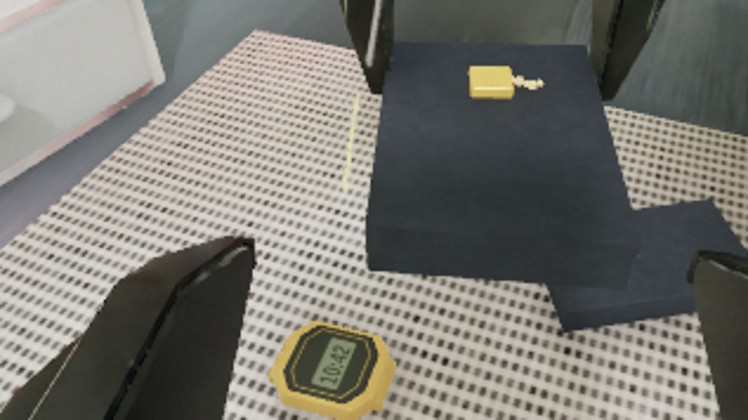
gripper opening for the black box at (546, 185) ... 1.8 inches
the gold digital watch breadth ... 1.6 inches
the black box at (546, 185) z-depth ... 5.0 inches
